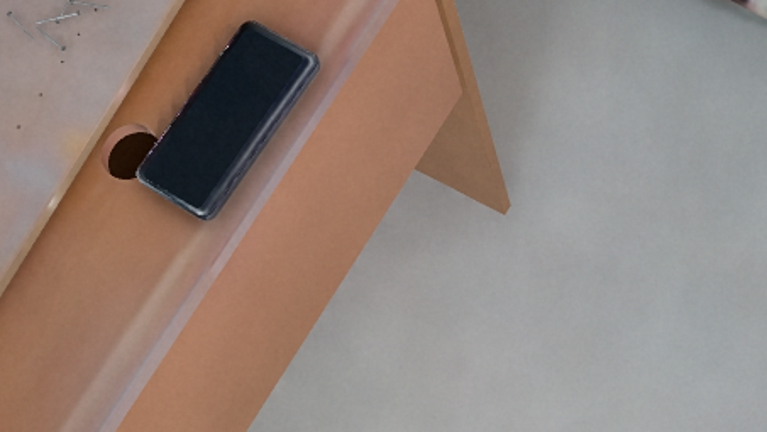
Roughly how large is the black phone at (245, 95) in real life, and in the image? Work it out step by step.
True size ≈ 16.4 cm
Edge pixels: (170, 201), (286, 39)
Apparent size = sqrt((286 - 170)^2 + (201 - 39)^2) = 199 px
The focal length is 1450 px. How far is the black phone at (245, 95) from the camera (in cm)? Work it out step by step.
Distance = focal length * true size / apparent size = 1450 * 16.4 / 199 = 119.5 cm
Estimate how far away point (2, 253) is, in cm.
117.4
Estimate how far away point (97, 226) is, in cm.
117.9
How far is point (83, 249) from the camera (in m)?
1.174
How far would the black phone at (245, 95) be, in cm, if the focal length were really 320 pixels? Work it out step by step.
Distance = focal length * true size / apparent size = 320 * 16.4 / 199 = 26.4 cm
